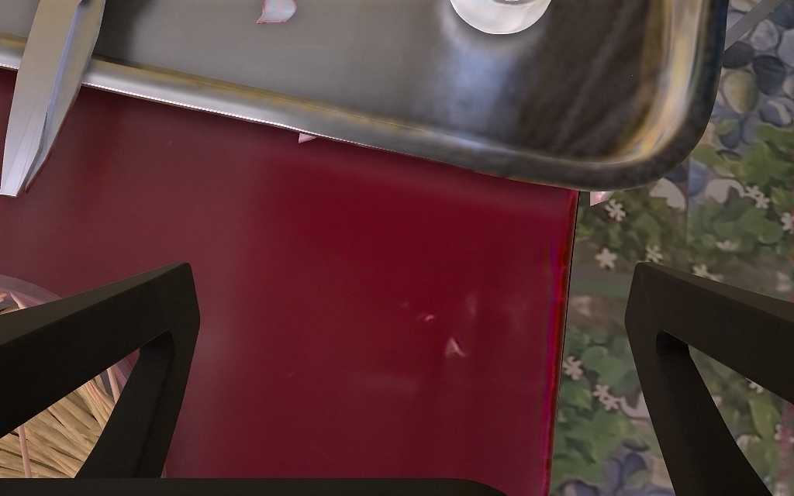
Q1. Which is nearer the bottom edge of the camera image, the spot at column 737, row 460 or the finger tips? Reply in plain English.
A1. The spot at column 737, row 460 is closer to the bottom edge than the finger tips.

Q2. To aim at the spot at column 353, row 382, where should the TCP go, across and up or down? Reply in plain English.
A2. Go 0.019 meters to the left and 0.089 meters down.

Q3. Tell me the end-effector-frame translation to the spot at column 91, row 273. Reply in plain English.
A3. Using the gripper's own axes, the move from the fingertips to the spot at column 91, row 273 is 0.116 meters to the left, 0.056 meters down and 0.098 meters forward.

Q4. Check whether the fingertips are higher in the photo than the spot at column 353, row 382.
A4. Yes.

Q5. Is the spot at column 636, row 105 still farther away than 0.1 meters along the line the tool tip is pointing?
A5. yes

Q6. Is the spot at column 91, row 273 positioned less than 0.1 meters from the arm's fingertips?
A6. no

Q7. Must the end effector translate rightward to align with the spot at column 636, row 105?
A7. yes

